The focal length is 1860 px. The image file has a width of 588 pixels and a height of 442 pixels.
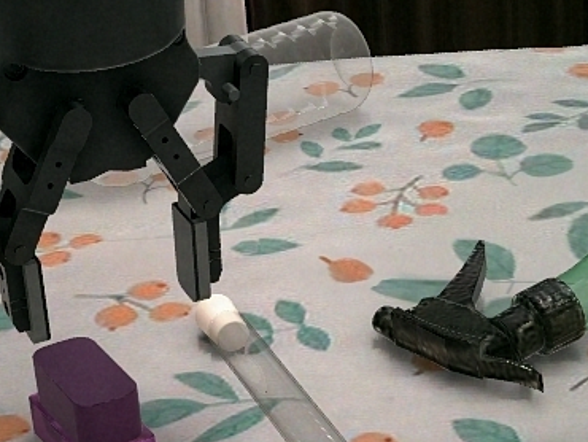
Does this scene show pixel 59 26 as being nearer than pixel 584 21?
Yes

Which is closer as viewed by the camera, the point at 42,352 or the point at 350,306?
the point at 42,352

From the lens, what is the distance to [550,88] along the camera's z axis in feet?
3.710

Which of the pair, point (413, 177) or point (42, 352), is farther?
point (413, 177)

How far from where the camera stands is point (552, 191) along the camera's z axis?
997 mm

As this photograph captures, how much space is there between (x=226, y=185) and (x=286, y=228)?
23.8cm

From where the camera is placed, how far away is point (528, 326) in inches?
32.15

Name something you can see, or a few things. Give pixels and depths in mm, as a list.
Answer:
- white cap (208,310): 862 mm

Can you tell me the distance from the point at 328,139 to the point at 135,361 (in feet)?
0.901

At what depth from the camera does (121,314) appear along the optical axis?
90.2cm

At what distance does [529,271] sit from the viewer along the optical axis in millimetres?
913

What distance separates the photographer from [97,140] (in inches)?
27.80

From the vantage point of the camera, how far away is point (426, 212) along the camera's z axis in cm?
98.3

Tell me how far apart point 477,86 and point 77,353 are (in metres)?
0.437

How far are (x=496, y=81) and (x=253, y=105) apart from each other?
1.459 ft

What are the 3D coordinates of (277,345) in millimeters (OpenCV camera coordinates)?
(-8, 58, 860)

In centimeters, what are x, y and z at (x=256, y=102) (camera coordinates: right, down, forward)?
(-1.5, -4.6, 72.7)

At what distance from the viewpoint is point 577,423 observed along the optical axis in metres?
0.781
